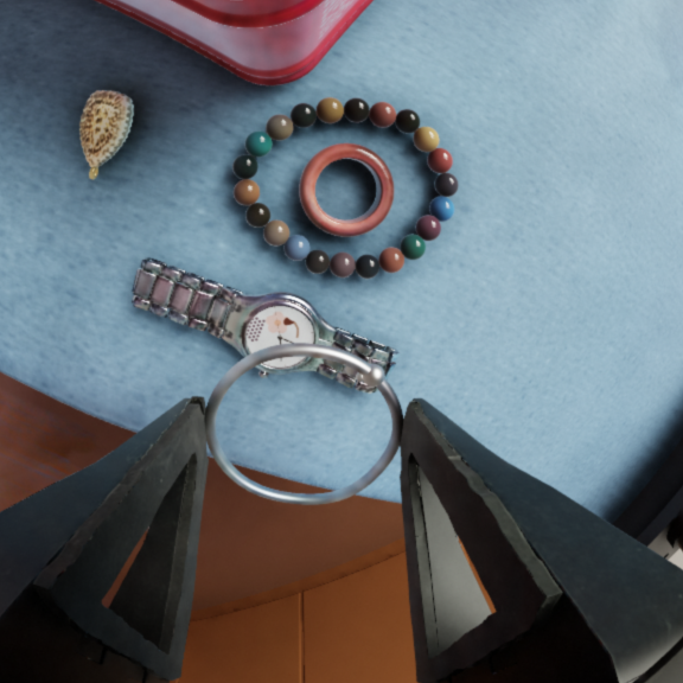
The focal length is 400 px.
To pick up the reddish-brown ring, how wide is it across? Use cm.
2.9
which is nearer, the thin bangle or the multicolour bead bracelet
thin bangle
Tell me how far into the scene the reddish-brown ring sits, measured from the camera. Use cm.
10.9
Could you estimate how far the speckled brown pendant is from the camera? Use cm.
10.4
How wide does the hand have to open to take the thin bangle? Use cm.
4.9
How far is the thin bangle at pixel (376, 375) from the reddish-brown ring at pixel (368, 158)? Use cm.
6.5
